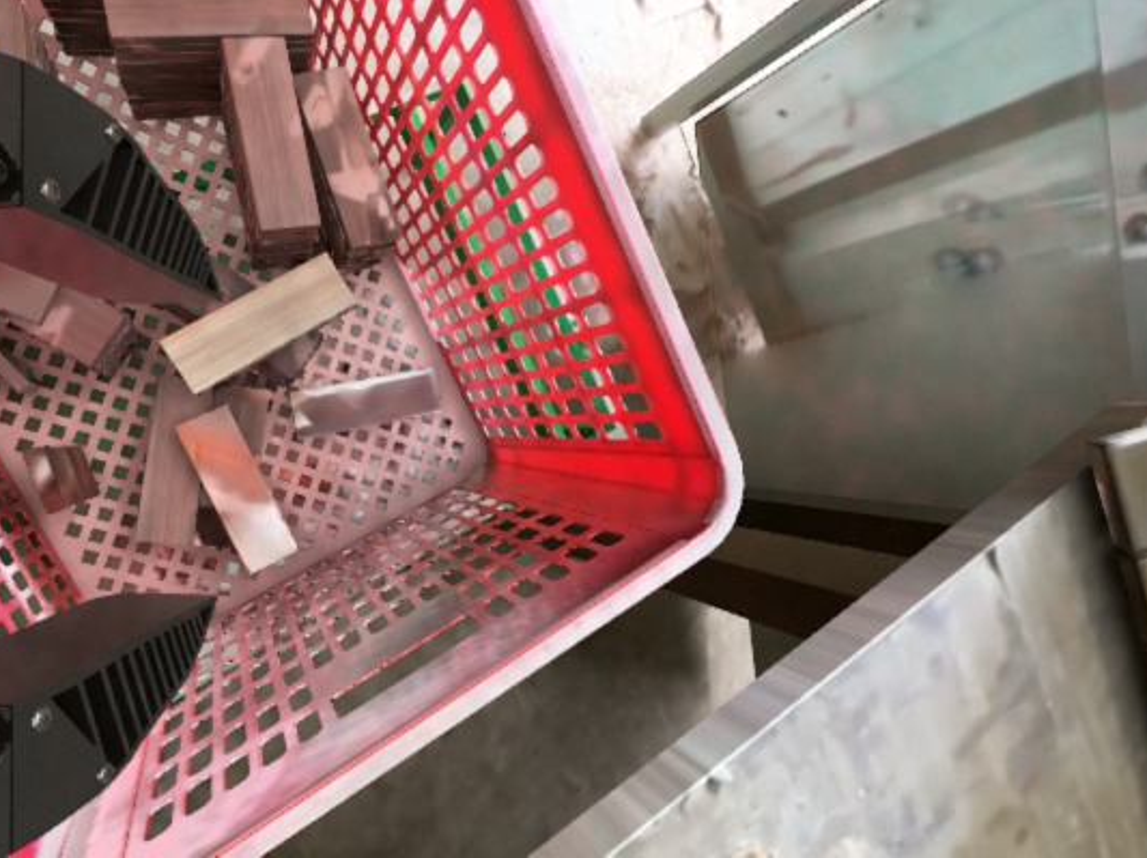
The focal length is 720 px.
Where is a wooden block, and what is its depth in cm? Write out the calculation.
Pixel: (235, 493)
Edge pixels: (200, 416), (273, 563)
Size in the image = sqrt((273 - 200)^2 + (563 - 416)^2) = 164 px
True size ≈ 14.6 cm
Distance = focal length * true size / size in the image = 720 * 14.6 / 164 = 64.1 cm
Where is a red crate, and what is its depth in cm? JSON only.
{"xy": [674, 517], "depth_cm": 43.1}
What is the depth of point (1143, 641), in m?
0.302
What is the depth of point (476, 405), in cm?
73.4
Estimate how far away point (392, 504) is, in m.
0.737
